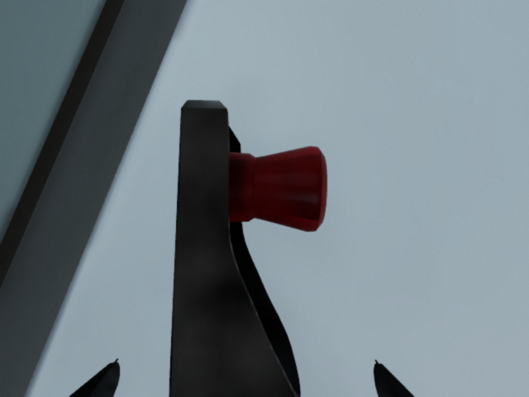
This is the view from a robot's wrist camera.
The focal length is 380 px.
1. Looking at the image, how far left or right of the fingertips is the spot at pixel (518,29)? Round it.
11 cm right
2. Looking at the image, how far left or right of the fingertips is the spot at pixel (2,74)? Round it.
10 cm left
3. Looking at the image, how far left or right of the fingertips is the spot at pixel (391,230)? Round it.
6 cm right
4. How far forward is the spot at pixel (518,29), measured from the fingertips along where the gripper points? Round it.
Approx. 6 cm
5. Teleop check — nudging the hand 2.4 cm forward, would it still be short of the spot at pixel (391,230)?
Yes
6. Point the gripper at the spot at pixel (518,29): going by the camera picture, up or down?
Up
